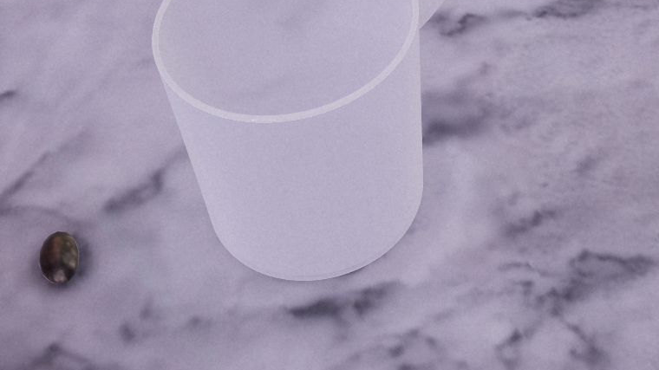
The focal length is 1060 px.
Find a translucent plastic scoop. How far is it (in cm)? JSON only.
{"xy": [255, 49], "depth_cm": 21.3}
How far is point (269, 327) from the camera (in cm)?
19.4
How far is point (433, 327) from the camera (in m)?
0.193
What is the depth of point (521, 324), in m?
0.193
